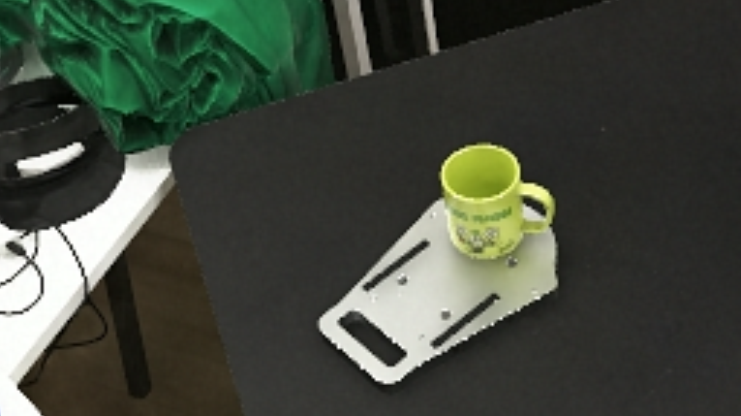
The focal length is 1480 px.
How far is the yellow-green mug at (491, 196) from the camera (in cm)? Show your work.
True size ≈ 12.1 cm
Opposite edges: (467, 148), (516, 246)
Apparent size = √((516 - 467)² + (246 - 148)²) = 110 px
Depth = focal length · true size / apparent size = 1480 · 12.1 / 110 = 162.8 cm
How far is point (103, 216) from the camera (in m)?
1.825
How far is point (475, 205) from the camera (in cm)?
156.8
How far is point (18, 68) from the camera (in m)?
1.994
